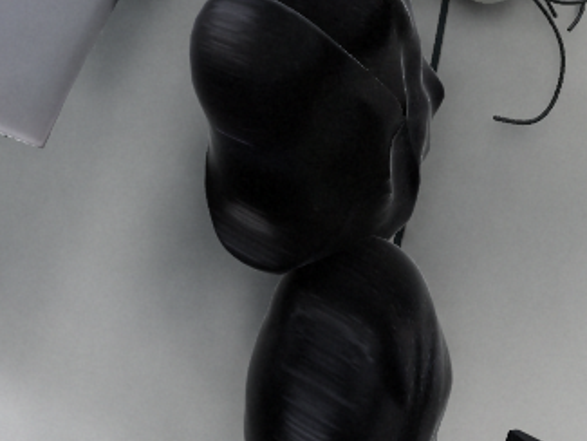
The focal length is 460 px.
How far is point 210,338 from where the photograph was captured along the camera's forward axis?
213 mm

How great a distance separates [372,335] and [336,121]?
62mm

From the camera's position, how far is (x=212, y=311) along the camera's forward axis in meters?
0.214

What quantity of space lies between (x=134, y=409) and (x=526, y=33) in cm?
28.4

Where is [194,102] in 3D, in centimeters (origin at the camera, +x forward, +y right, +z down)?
(22.2, -5.0, -5.8)

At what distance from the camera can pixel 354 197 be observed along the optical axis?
0.459 ft

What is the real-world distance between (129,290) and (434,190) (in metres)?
0.155

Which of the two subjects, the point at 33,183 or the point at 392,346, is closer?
the point at 392,346

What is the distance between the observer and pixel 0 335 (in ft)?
0.728

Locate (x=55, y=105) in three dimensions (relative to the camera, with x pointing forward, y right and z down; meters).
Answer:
(0.147, -0.085, -0.040)

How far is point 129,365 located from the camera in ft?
0.705

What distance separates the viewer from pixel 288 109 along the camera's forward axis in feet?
0.402

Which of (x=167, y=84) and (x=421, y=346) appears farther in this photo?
(x=167, y=84)

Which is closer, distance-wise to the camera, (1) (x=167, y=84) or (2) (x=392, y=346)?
(2) (x=392, y=346)

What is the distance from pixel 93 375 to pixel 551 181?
0.831 ft

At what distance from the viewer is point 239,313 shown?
0.697ft

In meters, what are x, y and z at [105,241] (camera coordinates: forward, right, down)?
(0.220, -0.095, 0.011)

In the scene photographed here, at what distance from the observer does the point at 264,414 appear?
0.422 feet

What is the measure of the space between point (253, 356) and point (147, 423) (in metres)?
0.107

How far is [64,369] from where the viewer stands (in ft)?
0.713
